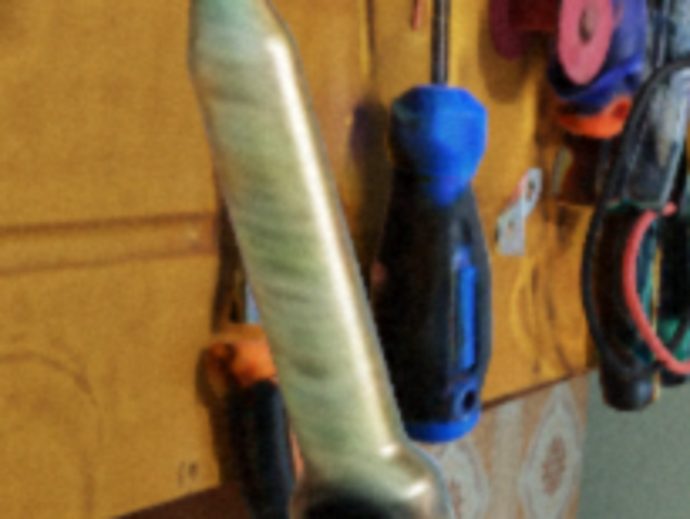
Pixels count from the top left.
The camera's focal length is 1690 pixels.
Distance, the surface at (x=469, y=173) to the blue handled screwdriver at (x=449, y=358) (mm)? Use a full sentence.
The direct distance between the surface at (x=469, y=173) and the blue handled screwdriver at (x=449, y=358) works out to 52 mm.
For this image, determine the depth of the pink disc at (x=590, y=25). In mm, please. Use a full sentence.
From the lens, the pink disc at (x=590, y=25) is about 531 mm away.
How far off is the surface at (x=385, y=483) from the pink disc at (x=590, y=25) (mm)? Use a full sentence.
A straight line from the pink disc at (x=590, y=25) to the surface at (x=385, y=483) would be 426 mm long.
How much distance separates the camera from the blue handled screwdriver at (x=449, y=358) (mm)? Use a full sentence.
The estimated depth of the blue handled screwdriver at (x=449, y=358) from the camera is 467 mm.
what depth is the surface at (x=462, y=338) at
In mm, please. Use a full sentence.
The estimated depth of the surface at (x=462, y=338) from the camera is 460 mm.
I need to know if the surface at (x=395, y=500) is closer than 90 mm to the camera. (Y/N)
N.
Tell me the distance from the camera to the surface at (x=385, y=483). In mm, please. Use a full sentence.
By my estimate, the surface at (x=385, y=483) is 122 mm from the camera.
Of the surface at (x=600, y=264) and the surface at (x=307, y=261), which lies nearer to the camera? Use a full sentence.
Out of the surface at (x=600, y=264) and the surface at (x=307, y=261), closest to the camera is the surface at (x=307, y=261).
